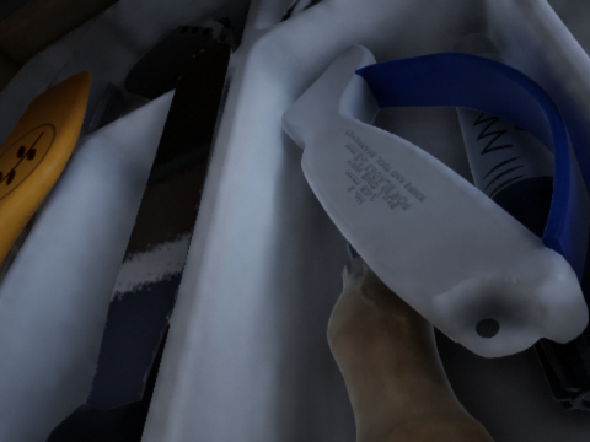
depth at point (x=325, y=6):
7.1 inches
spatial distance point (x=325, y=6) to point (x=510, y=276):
5.5 inches
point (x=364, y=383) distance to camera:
3.7 inches
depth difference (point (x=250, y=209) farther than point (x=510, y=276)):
2.5 inches
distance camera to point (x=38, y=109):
9.4 inches
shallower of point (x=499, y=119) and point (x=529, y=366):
point (x=529, y=366)
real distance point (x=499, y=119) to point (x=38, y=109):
8.7 inches
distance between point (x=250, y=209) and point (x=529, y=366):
3.4 inches
